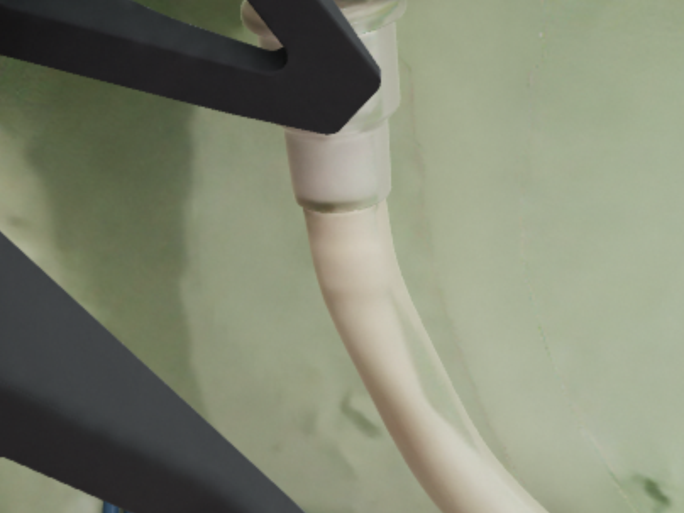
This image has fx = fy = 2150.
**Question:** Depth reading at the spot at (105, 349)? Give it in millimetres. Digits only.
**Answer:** 235

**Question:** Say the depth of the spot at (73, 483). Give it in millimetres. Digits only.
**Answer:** 235

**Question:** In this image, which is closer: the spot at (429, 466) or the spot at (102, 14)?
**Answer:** spot at (102, 14)

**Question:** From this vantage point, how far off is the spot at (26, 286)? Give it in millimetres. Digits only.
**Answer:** 226

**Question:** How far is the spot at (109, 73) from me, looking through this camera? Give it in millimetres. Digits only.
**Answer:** 343

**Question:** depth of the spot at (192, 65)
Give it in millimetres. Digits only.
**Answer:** 341

